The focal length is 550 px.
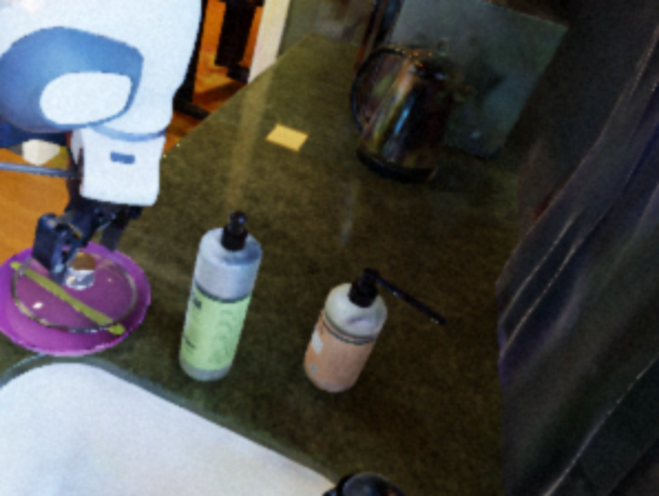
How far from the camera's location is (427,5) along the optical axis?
1127 mm

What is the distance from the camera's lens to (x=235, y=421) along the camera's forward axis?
0.581m

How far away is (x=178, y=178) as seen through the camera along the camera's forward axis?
898mm

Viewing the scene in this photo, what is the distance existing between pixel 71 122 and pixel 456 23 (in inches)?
36.66

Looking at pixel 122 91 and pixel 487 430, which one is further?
pixel 487 430

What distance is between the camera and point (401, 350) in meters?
0.744

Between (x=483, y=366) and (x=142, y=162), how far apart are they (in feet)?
1.727

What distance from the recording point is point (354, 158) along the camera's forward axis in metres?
1.133

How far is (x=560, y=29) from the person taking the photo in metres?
1.106

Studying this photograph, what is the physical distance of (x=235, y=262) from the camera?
0.506 m

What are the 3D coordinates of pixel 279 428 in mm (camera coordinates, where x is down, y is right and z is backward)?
(194, -61, -592)

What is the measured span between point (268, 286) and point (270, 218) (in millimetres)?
164

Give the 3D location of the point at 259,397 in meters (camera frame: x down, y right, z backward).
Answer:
(0.168, -0.086, -0.614)

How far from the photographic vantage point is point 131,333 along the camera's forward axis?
62.3 centimetres

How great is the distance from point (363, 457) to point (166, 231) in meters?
0.413
